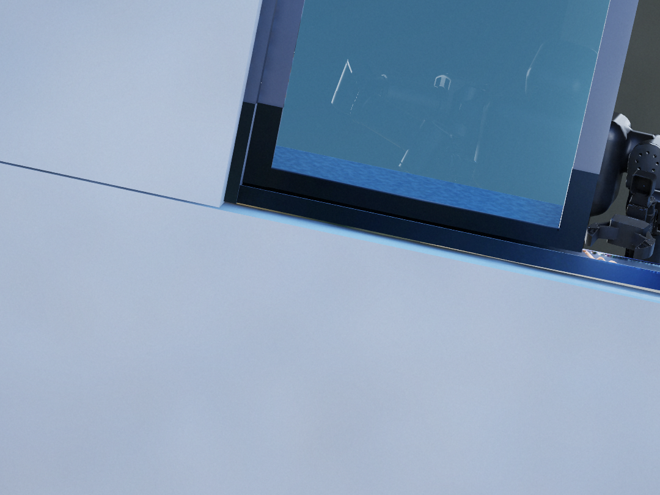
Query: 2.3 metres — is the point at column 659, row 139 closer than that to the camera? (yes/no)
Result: No
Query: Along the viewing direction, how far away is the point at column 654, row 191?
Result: 4.56 metres
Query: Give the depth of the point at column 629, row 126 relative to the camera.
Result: 4.77 metres
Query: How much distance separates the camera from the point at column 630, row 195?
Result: 4.60 metres
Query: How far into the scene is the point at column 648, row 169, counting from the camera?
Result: 4.66 metres
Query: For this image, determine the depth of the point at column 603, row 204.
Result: 4.70 metres
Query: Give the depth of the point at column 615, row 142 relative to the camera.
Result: 4.66 metres
